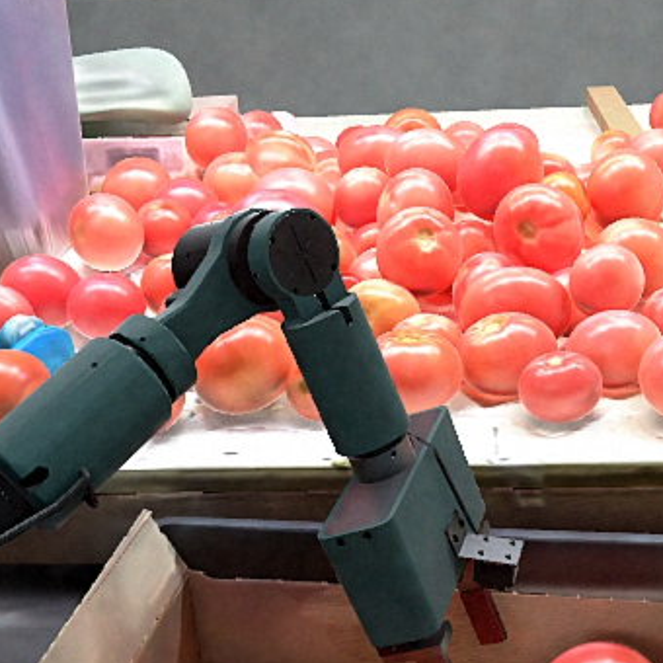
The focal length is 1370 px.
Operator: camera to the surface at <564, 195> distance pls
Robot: about 4.3 feet
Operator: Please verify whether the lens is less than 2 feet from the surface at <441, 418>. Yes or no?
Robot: no
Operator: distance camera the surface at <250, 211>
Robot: about 2.5 feet
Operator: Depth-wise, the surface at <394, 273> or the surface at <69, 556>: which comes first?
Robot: the surface at <69, 556>
